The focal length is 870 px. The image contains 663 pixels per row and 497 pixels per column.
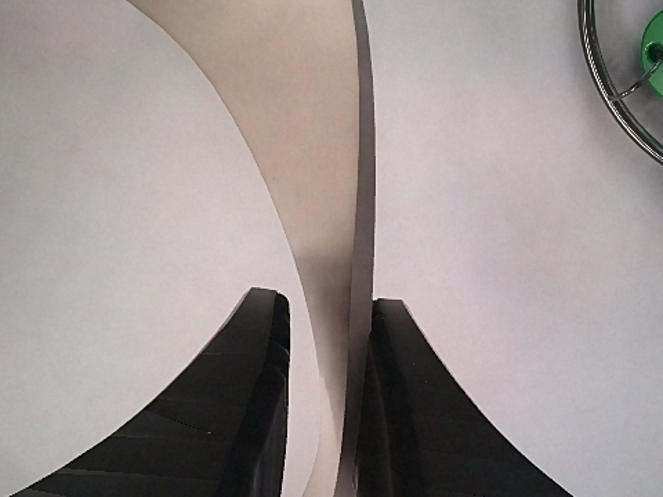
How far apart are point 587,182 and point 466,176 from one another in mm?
27

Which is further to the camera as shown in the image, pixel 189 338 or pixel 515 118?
pixel 189 338

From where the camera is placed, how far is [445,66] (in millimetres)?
185

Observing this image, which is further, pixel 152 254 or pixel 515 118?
pixel 152 254

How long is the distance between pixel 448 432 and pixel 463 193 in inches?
4.68

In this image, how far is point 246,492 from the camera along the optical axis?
0.072 meters

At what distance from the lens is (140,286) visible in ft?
0.700

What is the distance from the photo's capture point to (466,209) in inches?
7.79

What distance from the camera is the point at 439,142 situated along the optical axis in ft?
0.631

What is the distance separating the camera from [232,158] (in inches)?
7.80

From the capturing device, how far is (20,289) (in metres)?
0.217

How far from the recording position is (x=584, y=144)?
189 millimetres

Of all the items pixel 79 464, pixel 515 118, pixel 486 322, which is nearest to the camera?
pixel 79 464

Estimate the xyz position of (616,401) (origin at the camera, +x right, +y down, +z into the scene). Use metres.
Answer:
(0.070, 0.038, 0.214)

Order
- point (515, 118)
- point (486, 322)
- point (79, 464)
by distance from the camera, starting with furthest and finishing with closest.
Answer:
point (486, 322), point (515, 118), point (79, 464)

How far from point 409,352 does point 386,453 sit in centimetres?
1.7

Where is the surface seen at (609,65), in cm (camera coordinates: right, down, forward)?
(5.9, -3.9, 18.2)

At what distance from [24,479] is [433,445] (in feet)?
0.628

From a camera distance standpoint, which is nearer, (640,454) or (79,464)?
(79,464)

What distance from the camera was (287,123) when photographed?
10.3 centimetres

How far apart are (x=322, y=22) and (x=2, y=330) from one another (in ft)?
0.532

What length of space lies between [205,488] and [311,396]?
15.2cm

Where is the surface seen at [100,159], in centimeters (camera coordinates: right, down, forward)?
(-5.4, -2.1, 20.1)
